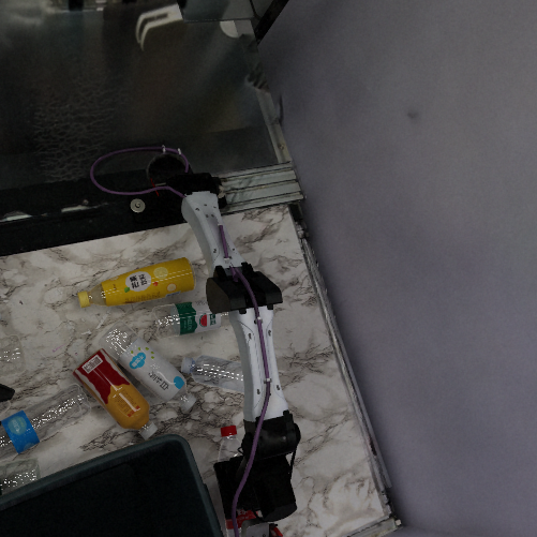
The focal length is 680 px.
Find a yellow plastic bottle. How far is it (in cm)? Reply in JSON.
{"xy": [158, 280], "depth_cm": 128.7}
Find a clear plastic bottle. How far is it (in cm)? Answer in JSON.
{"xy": [28, 420], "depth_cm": 114.1}
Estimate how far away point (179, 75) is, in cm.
149.2
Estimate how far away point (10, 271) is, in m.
1.250
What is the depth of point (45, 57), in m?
1.381
